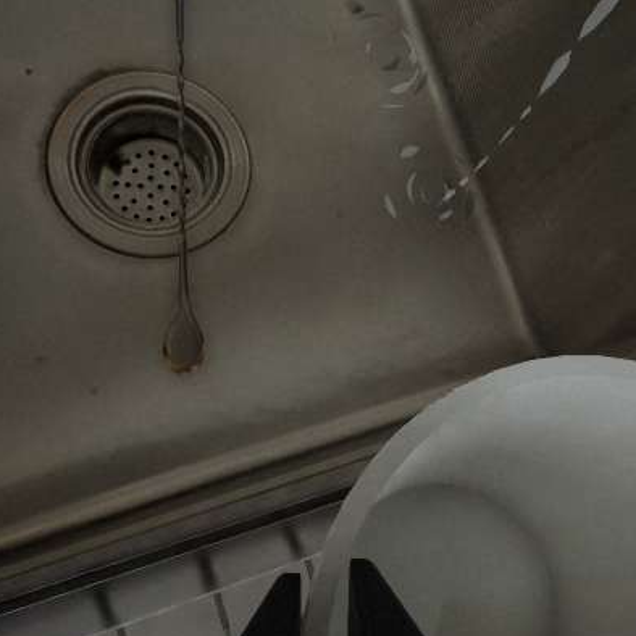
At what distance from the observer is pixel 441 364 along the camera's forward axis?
416mm

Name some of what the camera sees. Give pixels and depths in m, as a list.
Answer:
- twisted spoon fork utensil (176, 349): 0.390 m
- sink drain strainer (155, 123): 0.441 m

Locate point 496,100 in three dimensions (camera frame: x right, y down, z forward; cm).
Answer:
(10.0, -12.1, 41.9)

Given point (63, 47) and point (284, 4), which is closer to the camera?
point (63, 47)

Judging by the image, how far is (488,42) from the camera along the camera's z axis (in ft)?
1.351

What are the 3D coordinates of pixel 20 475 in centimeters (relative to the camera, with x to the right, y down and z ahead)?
(-14.7, 7.8, 36.4)

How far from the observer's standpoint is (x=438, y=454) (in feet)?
0.478

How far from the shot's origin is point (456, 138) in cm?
45.1

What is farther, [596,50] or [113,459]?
[113,459]

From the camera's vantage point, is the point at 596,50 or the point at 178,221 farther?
the point at 178,221

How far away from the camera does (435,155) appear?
446mm

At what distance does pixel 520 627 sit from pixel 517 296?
28.4cm

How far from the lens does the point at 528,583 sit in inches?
6.90

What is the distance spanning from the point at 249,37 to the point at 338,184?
0.103 metres

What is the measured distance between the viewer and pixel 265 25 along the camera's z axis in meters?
0.447

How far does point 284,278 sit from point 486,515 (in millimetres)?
253

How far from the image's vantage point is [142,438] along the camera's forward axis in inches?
14.90
